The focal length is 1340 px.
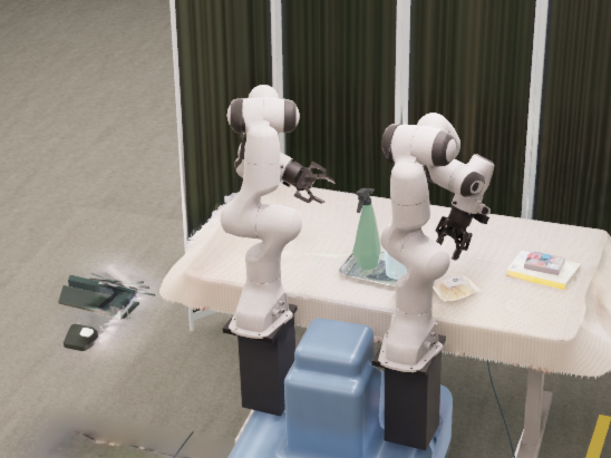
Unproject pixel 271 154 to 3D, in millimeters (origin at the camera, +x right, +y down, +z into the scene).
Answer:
(-102, -225, 4036)

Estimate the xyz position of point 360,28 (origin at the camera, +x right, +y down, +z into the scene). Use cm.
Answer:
(20.6, -75.1, 501.0)

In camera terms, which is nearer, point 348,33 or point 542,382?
point 542,382

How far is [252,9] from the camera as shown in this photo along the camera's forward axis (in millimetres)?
5057

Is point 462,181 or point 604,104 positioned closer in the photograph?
point 462,181

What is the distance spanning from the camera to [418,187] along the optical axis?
3799 millimetres

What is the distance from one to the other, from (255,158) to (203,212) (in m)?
1.330

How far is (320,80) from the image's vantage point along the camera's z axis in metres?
5.187

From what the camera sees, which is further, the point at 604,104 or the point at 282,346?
the point at 604,104

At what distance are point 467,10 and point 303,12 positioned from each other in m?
0.636

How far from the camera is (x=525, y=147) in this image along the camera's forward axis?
16.642 feet

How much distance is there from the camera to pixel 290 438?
4199mm

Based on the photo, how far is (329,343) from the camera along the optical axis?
161.83 inches

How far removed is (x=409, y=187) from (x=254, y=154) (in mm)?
520

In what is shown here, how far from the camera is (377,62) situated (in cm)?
505.2

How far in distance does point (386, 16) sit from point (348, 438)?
1.657m

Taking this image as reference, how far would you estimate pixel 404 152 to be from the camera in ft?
12.539
